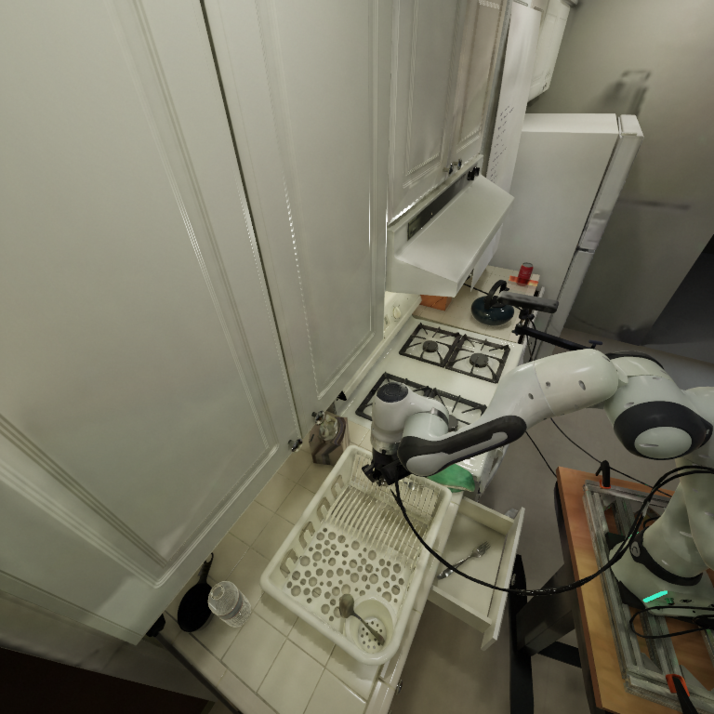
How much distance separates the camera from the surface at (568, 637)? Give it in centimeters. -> 151.3
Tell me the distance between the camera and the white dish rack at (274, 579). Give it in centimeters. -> 85.0
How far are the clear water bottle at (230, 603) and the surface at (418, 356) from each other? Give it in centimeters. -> 117.8
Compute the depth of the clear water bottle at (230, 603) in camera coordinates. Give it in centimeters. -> 74.9
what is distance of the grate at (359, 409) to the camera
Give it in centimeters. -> 134.3
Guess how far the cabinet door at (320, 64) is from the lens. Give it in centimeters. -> 42.2
